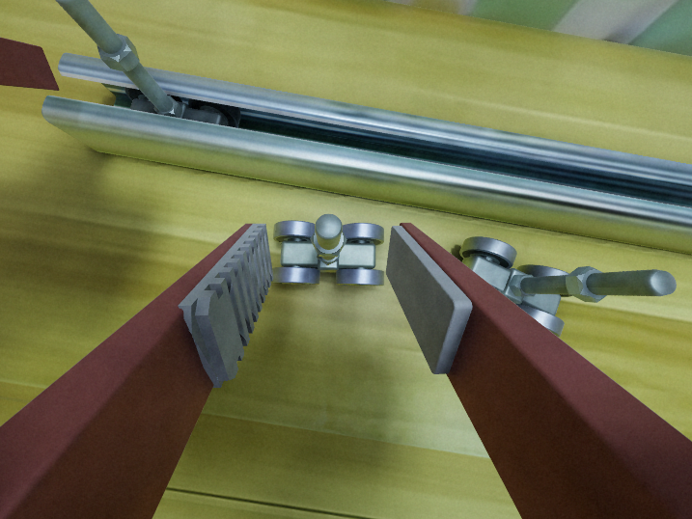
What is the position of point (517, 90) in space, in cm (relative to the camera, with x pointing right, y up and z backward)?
(15.7, 15.6, -21.7)

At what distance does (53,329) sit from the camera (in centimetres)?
15.6

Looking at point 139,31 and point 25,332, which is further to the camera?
point 139,31

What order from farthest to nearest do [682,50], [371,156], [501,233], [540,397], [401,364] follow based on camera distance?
1. [682,50]
2. [501,233]
3. [401,364]
4. [371,156]
5. [540,397]

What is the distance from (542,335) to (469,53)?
290 millimetres

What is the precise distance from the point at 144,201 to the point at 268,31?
189 millimetres

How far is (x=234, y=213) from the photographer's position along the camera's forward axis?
0.179m

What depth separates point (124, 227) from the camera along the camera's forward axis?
0.170 metres

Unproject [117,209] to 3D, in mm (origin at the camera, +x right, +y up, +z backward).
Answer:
(-184, 39, -172)

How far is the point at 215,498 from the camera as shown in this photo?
15.1cm

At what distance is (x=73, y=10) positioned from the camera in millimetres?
93

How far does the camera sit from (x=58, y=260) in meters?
0.163

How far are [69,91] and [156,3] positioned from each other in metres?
0.112

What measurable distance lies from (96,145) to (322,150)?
0.583 feet

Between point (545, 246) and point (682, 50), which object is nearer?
point (545, 246)

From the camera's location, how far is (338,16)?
21.2cm

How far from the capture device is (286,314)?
6.76 inches
